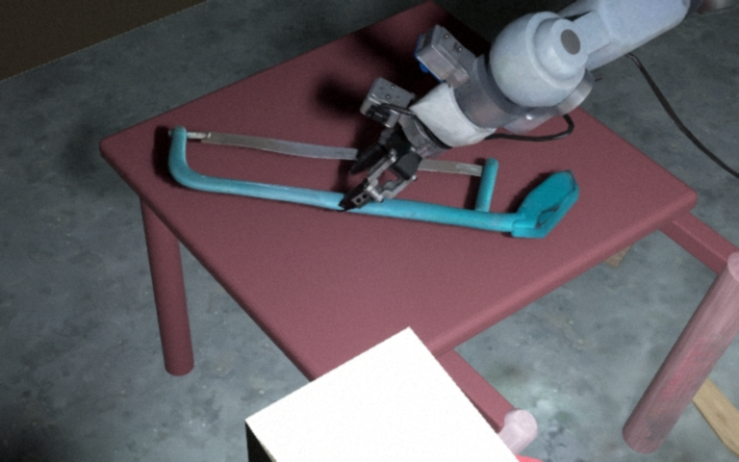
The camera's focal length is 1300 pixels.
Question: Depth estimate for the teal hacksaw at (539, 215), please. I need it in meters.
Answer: about 1.47 m

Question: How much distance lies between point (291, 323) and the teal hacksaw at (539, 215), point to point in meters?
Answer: about 0.31 m

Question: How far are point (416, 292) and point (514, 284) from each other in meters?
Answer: about 0.11 m

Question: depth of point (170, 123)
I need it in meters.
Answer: about 1.68 m

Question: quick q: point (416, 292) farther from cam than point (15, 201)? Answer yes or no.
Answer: no

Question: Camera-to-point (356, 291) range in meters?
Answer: about 1.47 m

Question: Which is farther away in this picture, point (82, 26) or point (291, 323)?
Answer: point (82, 26)

